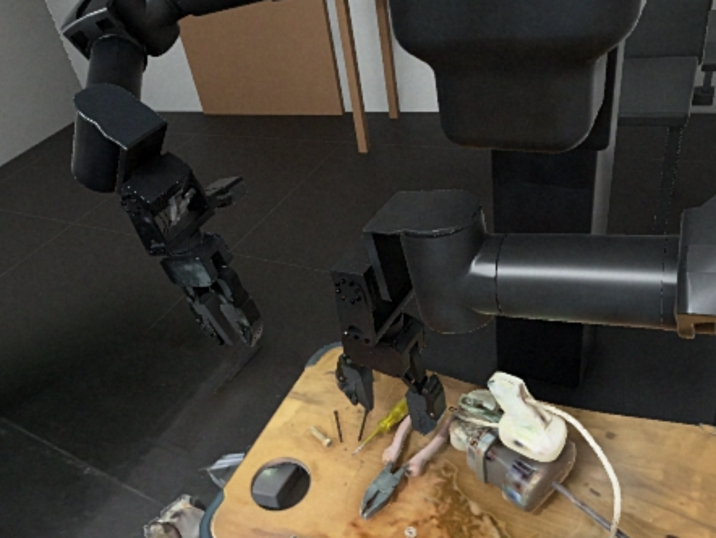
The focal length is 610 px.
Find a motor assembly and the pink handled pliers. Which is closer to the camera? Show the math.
Motor assembly: pixel (525, 444), depth ≈ 65.4 cm
Pink handled pliers: pixel (379, 488), depth ≈ 74.5 cm
Compare the depths: 65.4 < 74.5
Closer to the camera: motor assembly
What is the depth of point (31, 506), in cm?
151.4
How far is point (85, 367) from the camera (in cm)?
191.1
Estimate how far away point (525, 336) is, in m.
1.10
